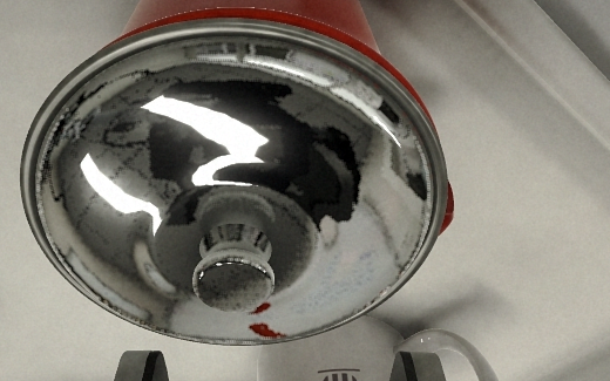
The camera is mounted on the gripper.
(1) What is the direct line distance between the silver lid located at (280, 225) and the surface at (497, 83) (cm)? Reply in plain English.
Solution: Straight-line distance, the silver lid located at (280, 225) to the surface at (497, 83): 12.2 centimetres.
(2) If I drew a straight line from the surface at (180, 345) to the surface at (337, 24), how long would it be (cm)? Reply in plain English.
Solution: From the surface at (180, 345) to the surface at (337, 24) it is 21.8 centimetres.
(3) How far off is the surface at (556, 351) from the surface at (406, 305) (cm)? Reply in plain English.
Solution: Going straight from the surface at (406, 305) to the surface at (556, 351) covers 9.9 centimetres.
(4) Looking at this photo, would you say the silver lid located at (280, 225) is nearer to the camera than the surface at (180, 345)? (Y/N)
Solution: Y
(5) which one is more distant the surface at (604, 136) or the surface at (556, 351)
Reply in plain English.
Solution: Between the surface at (604, 136) and the surface at (556, 351), the object deeper in the scene is the surface at (556, 351).
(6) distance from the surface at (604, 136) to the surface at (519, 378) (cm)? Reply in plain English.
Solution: Going straight from the surface at (604, 136) to the surface at (519, 378) covers 19.0 centimetres.
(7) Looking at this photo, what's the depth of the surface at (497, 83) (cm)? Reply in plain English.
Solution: The distance between the lens and the surface at (497, 83) is 20.2 centimetres.
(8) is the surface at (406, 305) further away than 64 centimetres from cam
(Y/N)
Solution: N
